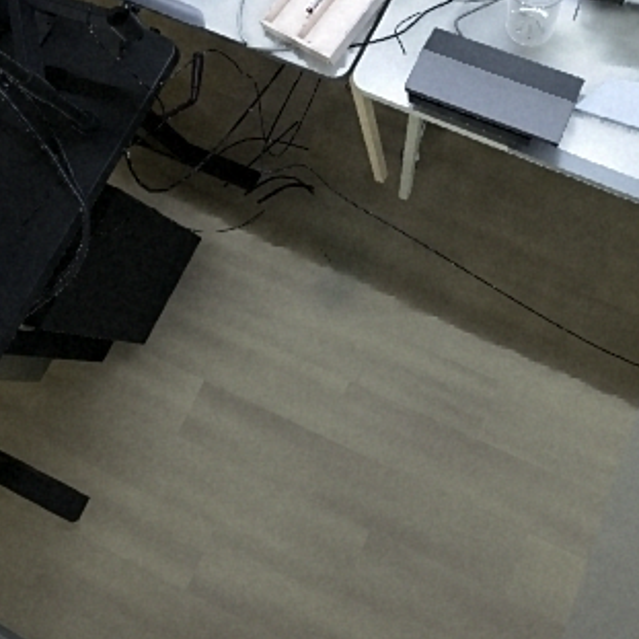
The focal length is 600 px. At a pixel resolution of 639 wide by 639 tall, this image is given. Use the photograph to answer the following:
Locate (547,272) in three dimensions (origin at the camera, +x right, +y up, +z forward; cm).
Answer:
(67.6, 13.9, 169.4)

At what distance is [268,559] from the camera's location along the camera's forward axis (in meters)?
1.795

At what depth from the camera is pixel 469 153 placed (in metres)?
1.787

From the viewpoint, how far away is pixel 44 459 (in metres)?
1.977

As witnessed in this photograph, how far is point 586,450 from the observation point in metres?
1.622

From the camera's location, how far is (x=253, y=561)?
1804 mm

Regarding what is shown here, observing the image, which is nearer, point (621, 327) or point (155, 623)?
point (621, 327)

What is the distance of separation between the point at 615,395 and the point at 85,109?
1465 millimetres

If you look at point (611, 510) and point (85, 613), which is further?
point (85, 613)

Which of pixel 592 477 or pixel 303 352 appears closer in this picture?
pixel 592 477

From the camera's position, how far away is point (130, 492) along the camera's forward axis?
190.7 centimetres

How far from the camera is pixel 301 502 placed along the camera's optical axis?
1.792 m

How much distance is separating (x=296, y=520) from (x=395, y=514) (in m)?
0.269

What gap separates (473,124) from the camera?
3.461 feet

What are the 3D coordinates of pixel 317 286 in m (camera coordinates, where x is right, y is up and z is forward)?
(0.007, 0.109, 1.851)

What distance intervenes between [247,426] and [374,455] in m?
0.373

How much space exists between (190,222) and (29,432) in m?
0.738

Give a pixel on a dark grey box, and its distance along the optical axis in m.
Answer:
(516, 97), 1.001 m
